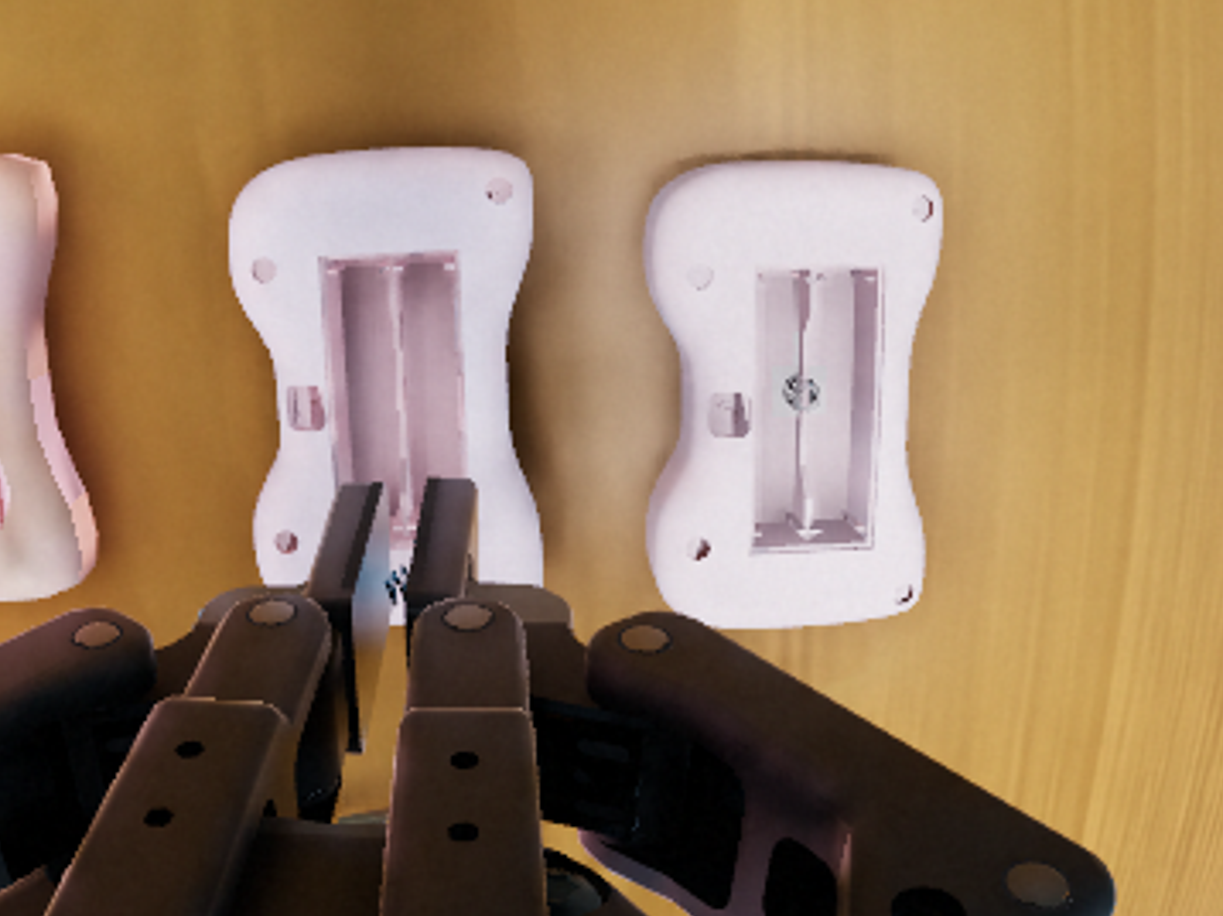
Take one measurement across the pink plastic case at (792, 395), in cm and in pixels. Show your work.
Actual size ≈ 8.3 cm
Edges: (792, 161), (792, 625)
Size in the image = 625 - 161 = 464 px
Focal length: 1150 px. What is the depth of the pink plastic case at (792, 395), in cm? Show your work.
Depth = focal length × actual size / size in the image = 1150 × 8.3 / 464 = 20.6 cm
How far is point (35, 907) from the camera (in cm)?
8.2
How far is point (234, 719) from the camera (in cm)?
9.6
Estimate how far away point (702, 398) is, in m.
0.196
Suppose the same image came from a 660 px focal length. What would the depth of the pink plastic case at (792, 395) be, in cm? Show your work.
Depth = focal length × actual size / size in the image = 660 × 8.3 / 464 = 11.8 cm
